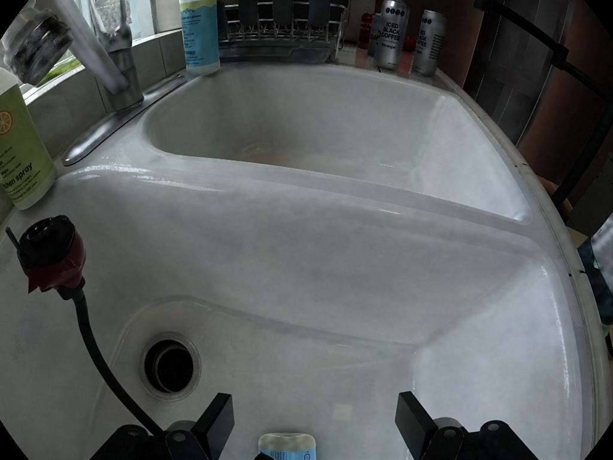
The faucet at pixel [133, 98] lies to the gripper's left.
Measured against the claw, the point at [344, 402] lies right.
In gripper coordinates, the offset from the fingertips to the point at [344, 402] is 48 mm right, 114 mm down and 175 mm forward.
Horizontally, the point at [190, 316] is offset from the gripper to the left.
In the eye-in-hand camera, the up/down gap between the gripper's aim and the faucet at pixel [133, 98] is 280 mm up.
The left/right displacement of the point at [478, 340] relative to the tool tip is 173 mm right.
